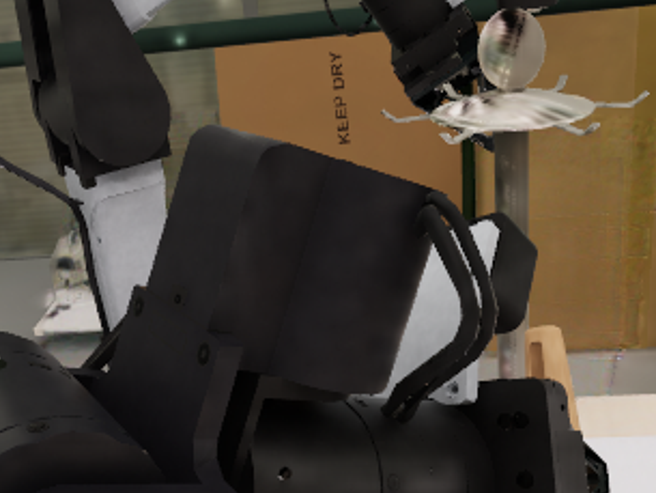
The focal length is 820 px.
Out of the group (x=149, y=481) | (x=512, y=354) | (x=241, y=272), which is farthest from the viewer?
(x=512, y=354)

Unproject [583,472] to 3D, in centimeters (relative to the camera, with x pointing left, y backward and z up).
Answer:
(-8.4, -27.3, -7.5)

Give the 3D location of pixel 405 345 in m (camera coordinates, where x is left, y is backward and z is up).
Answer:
(-0.028, -0.303, -0.036)

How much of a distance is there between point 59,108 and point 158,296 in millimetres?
340

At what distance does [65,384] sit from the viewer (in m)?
0.194

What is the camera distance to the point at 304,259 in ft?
0.683

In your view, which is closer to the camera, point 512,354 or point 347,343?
point 347,343

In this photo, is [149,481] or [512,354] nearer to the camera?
[149,481]

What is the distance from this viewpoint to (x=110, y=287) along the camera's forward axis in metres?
0.564

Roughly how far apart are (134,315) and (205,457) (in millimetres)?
51

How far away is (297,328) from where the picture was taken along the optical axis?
0.687ft

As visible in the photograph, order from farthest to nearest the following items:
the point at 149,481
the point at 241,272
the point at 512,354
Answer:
the point at 512,354, the point at 241,272, the point at 149,481

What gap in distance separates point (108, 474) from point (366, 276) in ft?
0.261

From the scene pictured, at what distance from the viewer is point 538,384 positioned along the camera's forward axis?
270mm

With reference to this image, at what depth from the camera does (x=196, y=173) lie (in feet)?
0.703

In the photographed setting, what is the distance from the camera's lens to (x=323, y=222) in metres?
0.207

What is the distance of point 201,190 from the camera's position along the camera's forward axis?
0.692 feet

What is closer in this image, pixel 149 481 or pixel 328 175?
pixel 149 481

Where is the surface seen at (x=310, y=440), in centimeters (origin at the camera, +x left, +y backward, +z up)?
(0.5, -22.6, -5.4)

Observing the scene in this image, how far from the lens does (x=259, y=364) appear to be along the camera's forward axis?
0.208 m

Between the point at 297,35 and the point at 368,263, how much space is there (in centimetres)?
106.0

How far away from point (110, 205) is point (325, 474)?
1.166 ft

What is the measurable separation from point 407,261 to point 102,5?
13.48 inches
